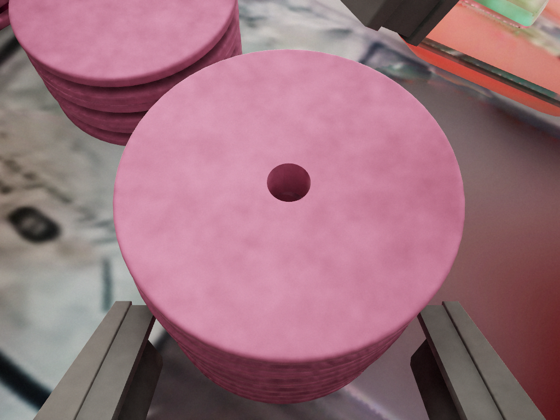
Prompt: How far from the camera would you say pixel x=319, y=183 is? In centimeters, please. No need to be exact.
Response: 13

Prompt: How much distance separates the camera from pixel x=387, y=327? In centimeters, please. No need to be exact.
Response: 12

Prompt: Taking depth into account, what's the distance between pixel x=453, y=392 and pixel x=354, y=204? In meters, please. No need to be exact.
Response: 0.05

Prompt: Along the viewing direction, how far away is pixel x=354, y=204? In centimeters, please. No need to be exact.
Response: 13

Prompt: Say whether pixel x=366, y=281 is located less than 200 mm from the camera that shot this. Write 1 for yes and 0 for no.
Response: 1

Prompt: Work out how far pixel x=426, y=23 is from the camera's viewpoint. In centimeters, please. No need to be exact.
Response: 11

